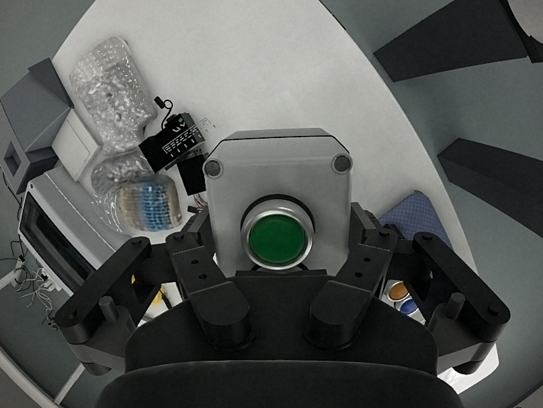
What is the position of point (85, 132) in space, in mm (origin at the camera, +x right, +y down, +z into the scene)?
(-272, -99, 312)

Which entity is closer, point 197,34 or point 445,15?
point 197,34

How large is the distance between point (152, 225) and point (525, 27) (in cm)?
63.2

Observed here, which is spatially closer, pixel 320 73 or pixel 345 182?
pixel 345 182

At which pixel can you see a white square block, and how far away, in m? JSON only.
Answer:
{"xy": [79, 138], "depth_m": 0.315}

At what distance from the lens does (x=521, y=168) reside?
525 millimetres

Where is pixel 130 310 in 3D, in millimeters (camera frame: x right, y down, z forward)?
(-53, 41, 85)

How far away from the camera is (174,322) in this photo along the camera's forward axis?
65mm

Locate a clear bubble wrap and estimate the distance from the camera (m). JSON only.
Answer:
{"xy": [107, 83], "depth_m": 0.274}

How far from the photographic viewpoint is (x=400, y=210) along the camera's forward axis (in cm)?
30.0

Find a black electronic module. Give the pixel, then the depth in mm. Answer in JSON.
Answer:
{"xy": [183, 142], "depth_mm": 286}

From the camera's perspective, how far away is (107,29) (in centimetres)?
26.6

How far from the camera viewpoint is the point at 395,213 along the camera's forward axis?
0.993ft

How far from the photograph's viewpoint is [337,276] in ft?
0.24

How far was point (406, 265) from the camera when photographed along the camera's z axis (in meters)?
0.10

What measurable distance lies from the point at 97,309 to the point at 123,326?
0.01m

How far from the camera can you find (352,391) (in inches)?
0.90

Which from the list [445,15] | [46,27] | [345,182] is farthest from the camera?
[46,27]

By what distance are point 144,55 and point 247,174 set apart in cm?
29.2

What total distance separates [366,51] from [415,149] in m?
0.78
